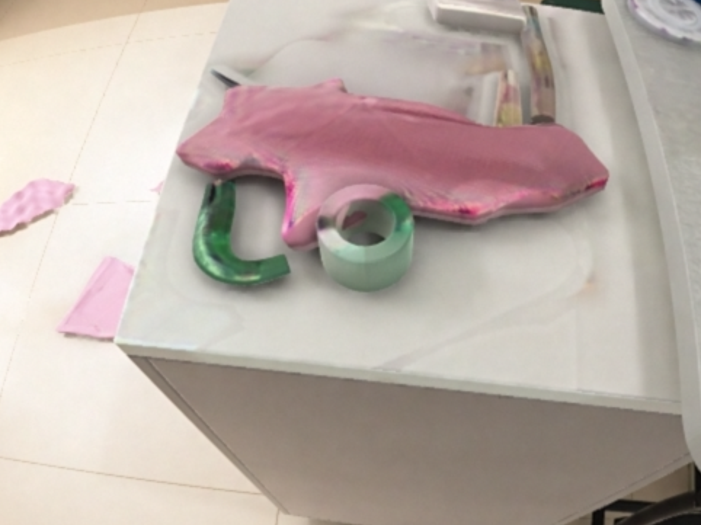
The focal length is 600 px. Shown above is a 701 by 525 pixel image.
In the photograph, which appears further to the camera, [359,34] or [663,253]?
[359,34]

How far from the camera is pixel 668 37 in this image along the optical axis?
37.3 cm

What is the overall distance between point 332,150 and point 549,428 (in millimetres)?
208

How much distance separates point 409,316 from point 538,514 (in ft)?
1.34

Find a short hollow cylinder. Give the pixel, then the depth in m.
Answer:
(371, 265), 0.300 m

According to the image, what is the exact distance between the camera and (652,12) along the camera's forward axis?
38.2 centimetres

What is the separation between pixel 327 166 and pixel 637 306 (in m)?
0.19

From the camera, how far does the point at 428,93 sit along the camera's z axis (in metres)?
0.41

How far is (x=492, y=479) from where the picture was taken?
18.79 inches

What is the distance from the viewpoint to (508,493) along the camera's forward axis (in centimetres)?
52.1

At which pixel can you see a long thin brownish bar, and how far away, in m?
[538,67], 0.399 m

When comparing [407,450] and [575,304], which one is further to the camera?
[407,450]

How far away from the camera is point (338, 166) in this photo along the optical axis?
13.40 inches

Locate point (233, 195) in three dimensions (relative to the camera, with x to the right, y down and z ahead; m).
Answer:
(-0.068, -0.040, 0.352)

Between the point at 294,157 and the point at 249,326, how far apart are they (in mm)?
103

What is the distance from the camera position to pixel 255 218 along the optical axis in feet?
1.17

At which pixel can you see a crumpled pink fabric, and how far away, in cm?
[341, 140], 35.2 cm

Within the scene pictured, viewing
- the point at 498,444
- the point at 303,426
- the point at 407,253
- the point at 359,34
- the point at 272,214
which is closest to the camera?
the point at 407,253

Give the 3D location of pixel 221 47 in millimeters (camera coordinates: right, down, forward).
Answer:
(-94, -172, 448)

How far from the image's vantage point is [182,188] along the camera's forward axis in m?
0.37

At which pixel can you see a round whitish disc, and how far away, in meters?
(681,28), 0.373 meters
